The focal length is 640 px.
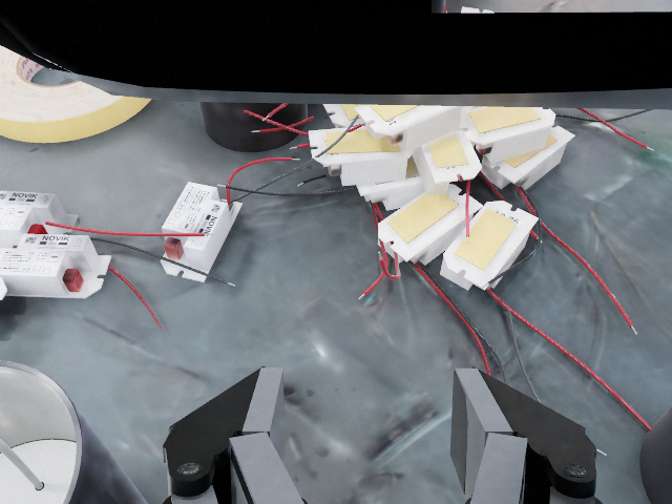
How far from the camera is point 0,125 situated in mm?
612

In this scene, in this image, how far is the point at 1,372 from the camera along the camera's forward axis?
0.289 meters

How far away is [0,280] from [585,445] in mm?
464

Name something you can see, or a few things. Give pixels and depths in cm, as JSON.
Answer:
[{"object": "taped driver", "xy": [437, 213], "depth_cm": 52.3}]

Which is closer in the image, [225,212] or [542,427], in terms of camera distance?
[542,427]

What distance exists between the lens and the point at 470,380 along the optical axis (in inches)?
6.53

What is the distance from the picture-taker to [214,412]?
5.88 inches

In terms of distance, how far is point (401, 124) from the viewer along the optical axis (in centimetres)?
50.9

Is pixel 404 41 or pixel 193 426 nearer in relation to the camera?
pixel 404 41

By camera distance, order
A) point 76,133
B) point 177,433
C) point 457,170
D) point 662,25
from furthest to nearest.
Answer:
point 76,133
point 457,170
point 177,433
point 662,25

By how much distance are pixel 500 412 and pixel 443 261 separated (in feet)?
1.189

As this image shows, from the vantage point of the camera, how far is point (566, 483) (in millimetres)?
122

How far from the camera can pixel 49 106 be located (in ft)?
2.013

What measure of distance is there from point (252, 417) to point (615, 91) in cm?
13.8

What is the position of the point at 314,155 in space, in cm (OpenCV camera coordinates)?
(-1.8, -7.9, 52.7)

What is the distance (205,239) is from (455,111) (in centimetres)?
22.7

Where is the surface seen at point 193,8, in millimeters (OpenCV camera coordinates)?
(-4, -7, 19)

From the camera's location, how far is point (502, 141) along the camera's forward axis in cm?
54.0
